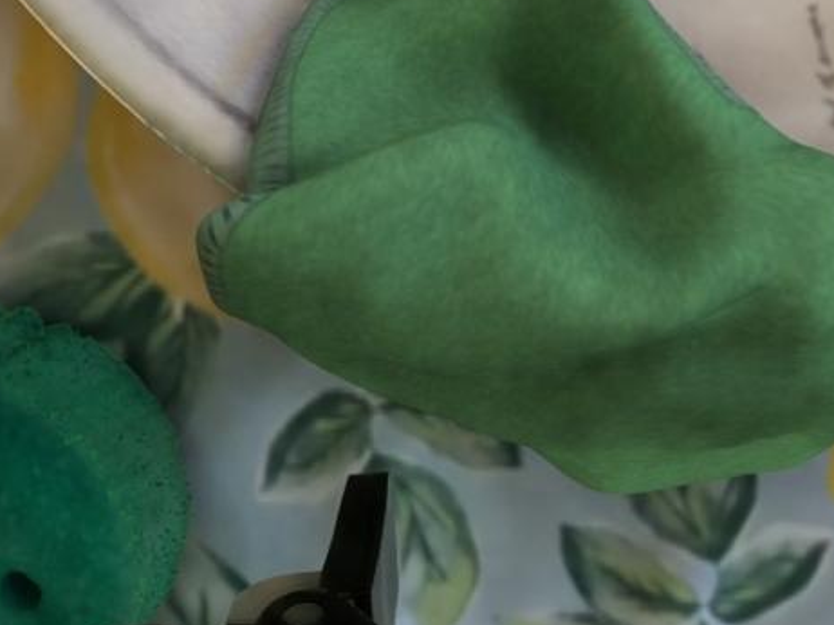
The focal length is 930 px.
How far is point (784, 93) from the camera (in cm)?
18.8
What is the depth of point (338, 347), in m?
0.145
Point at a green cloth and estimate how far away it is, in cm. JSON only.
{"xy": [609, 232], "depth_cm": 14.6}
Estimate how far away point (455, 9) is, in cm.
16.1
